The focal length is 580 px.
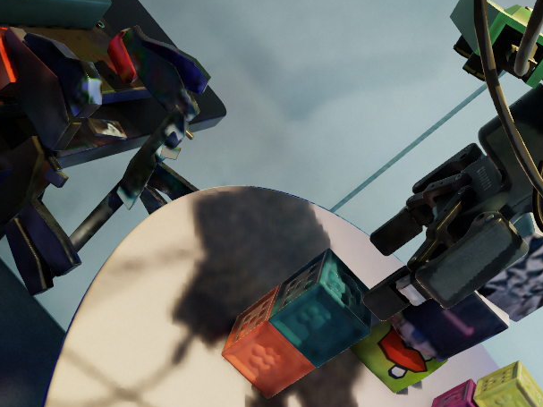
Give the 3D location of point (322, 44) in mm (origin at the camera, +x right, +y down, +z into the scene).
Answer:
(108, -334, 1263)

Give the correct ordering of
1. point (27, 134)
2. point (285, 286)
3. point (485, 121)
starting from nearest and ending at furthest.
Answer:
point (285, 286) → point (27, 134) → point (485, 121)

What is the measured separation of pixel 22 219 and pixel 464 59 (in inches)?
38.13

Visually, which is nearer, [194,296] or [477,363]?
[194,296]

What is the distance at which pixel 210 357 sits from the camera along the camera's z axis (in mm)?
439

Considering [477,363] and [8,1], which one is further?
[477,363]

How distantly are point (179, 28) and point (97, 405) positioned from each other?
114.7cm

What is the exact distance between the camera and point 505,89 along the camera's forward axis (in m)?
1.17

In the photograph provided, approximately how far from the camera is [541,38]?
0.888 ft

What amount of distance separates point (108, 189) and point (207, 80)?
1.03m

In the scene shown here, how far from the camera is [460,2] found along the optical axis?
1.263 feet

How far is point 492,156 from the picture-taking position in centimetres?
34.9

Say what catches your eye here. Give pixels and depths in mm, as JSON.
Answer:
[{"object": "teal block", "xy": [308, 310], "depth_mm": 414}, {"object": "orange block", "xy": [271, 370], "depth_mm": 445}]

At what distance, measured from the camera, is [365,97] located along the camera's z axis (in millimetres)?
1261

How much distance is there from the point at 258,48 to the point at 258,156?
0.24 meters

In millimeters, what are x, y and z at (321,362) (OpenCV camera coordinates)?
(37, 119, 428)

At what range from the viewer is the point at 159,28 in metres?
0.84

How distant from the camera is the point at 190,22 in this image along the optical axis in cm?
134.8
